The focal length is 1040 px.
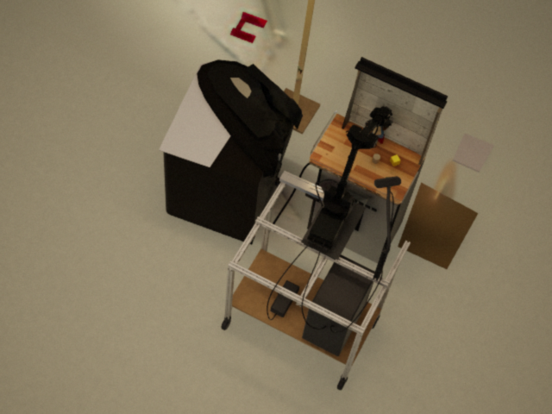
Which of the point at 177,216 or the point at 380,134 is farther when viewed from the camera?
the point at 177,216

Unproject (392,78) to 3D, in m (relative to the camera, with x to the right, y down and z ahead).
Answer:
(0.419, -0.462, 3.767)

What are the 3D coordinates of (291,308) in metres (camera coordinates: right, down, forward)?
(0.059, 0.397, 4.093)

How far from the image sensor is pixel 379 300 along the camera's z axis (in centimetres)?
374.6

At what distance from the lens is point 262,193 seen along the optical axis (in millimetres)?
4221

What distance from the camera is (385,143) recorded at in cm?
406.6

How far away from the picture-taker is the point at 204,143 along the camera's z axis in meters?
4.066

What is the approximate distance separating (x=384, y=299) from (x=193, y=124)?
1.012 m

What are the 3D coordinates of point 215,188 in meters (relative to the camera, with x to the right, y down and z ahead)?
(-0.240, -0.073, 4.126)

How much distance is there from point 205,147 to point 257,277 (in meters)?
0.615

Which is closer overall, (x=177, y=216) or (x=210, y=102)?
(x=210, y=102)

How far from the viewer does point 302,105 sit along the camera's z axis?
4765mm

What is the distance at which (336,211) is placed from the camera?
3.761 m

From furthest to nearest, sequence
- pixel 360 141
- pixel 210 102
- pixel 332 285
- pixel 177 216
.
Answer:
pixel 177 216 > pixel 210 102 > pixel 332 285 > pixel 360 141

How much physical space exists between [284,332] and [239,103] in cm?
91.2

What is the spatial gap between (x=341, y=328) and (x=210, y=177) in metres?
0.795

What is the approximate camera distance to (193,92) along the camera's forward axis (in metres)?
4.182

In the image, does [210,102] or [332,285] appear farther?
[210,102]

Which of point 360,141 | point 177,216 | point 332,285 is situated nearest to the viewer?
point 360,141

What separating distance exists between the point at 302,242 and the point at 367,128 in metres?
0.488

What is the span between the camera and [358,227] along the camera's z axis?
4.226 meters

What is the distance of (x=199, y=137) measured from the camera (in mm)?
4078

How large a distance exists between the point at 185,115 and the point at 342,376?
119.6 centimetres
